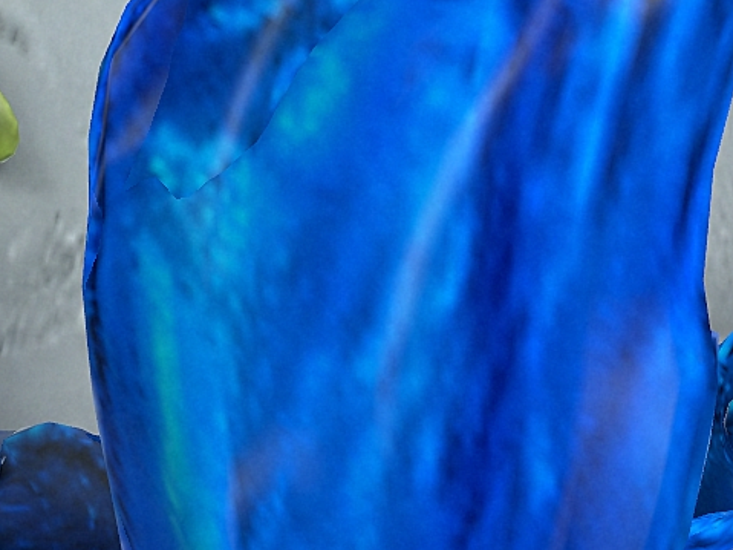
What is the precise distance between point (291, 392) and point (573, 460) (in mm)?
27

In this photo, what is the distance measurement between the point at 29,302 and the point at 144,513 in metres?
0.206

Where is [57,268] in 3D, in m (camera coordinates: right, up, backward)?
(-0.074, 0.001, -0.316)

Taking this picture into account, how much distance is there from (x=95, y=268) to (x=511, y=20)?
0.042m

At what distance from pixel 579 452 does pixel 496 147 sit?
0.097 ft

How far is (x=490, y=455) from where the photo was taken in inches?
4.53

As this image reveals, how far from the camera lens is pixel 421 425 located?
11.0 cm

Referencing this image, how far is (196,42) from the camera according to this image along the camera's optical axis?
11.5cm

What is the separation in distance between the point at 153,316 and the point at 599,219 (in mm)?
39

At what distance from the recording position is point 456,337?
4.32 inches

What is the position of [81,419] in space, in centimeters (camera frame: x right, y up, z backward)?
(-6.5, -3.3, -30.4)

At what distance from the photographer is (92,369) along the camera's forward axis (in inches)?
4.65

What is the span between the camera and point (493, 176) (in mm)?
109

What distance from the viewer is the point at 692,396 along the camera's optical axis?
11.9 cm

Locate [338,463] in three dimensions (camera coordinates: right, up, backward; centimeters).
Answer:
(-0.2, -1.6, -11.0)

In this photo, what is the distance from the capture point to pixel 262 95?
11.5 centimetres

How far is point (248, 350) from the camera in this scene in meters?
0.110
